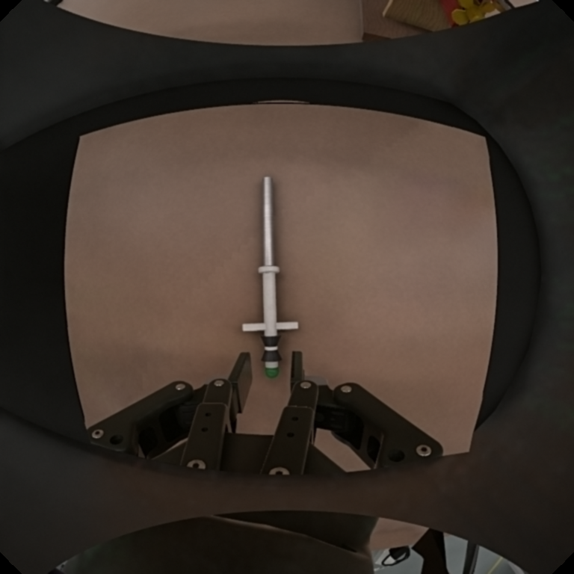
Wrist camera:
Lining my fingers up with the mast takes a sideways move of 0.3 cm left.
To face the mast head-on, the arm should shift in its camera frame down.
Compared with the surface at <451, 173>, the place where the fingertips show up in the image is lower.
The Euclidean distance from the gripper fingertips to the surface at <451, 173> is 22.1 cm.
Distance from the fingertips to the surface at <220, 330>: 5.7 cm.
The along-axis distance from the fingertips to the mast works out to 1.5 cm.
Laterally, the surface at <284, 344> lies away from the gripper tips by 0.6 cm right.
